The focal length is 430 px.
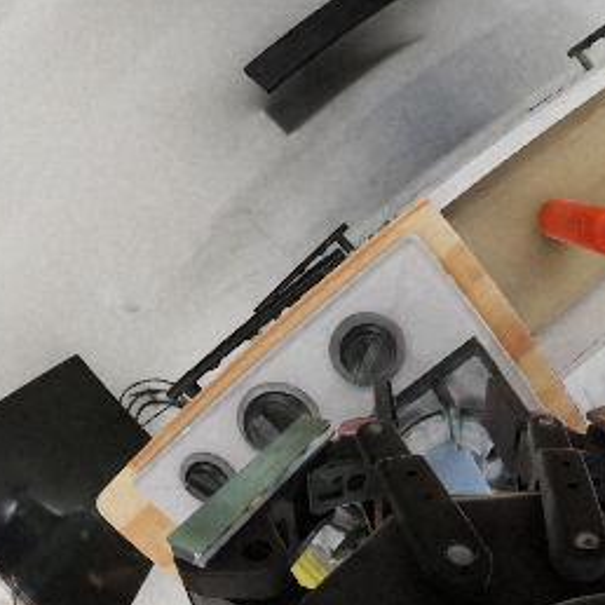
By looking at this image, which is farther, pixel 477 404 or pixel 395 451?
pixel 477 404

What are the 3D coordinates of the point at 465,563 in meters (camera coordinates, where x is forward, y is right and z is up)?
(0.059, 0.027, -0.043)

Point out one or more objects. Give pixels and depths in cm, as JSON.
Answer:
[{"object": "red bottle", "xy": [585, 216], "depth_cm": 24.6}, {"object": "stove knob", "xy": [369, 362], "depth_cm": 24.7}]

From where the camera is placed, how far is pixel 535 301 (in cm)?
34.2

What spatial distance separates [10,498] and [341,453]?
751 mm

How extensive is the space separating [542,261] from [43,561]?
820mm

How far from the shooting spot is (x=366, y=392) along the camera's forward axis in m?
0.275

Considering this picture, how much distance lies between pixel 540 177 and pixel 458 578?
13.59 inches

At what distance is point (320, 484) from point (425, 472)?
34 mm

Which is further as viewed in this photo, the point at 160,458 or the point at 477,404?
the point at 160,458

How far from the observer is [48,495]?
0.646 metres

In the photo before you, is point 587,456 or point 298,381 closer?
point 587,456

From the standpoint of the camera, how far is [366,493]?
115mm

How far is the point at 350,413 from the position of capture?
0.279m

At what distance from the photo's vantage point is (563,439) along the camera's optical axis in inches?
3.92

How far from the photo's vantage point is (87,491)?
0.727 m

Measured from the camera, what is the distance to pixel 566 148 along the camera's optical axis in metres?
0.306

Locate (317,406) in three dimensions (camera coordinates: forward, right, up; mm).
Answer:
(281, 10, -69)
